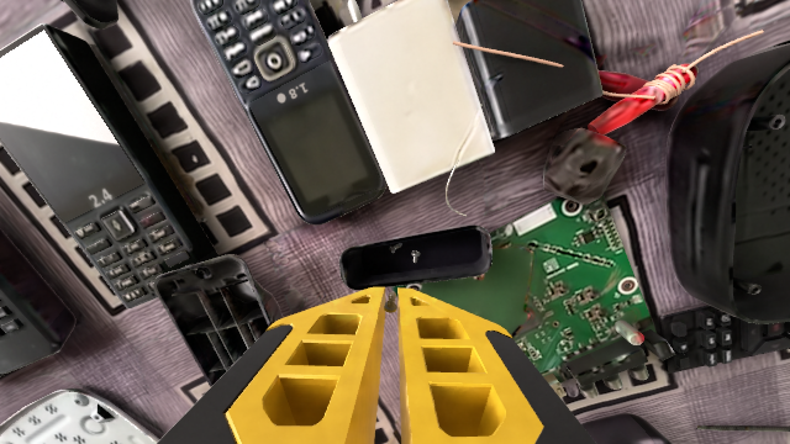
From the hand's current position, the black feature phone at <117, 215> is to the left.
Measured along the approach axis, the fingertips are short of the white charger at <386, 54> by 5.7 cm.
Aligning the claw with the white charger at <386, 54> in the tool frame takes 0.3 cm left and 7.5 cm up.
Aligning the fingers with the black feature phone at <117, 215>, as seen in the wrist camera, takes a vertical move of 0.6 cm up.
